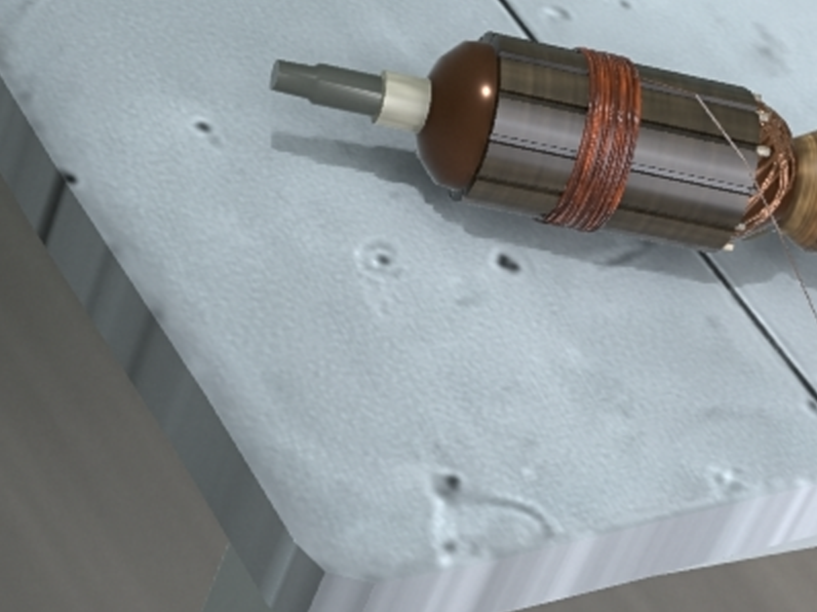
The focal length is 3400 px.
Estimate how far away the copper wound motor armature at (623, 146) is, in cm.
65.2
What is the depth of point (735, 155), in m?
0.648
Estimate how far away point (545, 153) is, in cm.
63.7
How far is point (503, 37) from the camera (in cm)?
64.4
